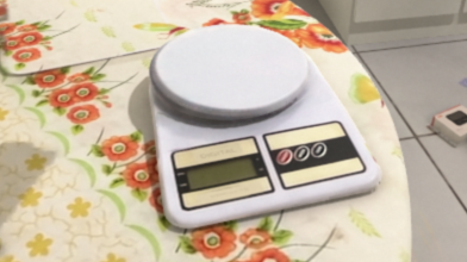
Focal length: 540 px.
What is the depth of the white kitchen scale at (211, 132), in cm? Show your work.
True size ≈ 15.5 cm
Edges: (154, 136), (338, 98)
Size in the image = √((338 − 154)² + (136 − 98)²) = 188 px
Distance = focal length × true size ÷ size in the image = 540 × 15.5 ÷ 188 = 44.5 cm
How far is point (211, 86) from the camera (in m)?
0.448
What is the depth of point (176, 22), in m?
0.608
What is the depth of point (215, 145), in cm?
41.2
